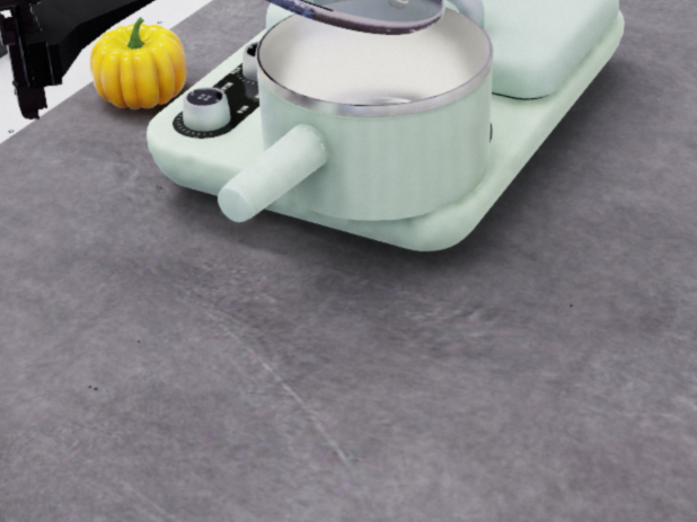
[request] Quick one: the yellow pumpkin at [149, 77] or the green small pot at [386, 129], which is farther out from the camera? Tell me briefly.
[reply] The yellow pumpkin is the farther one.
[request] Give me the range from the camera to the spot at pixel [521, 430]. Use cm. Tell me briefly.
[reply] It's roughly 82.7 centimetres from the lens.
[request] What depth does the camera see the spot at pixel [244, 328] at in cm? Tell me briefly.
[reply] Its depth is about 91.4 centimetres.
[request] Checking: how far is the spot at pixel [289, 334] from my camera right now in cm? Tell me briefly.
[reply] The depth is 90.8 centimetres.
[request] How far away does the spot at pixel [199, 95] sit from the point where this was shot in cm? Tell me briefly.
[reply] Its depth is about 102.2 centimetres.
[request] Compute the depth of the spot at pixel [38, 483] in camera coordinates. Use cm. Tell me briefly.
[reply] That's 80.3 centimetres.
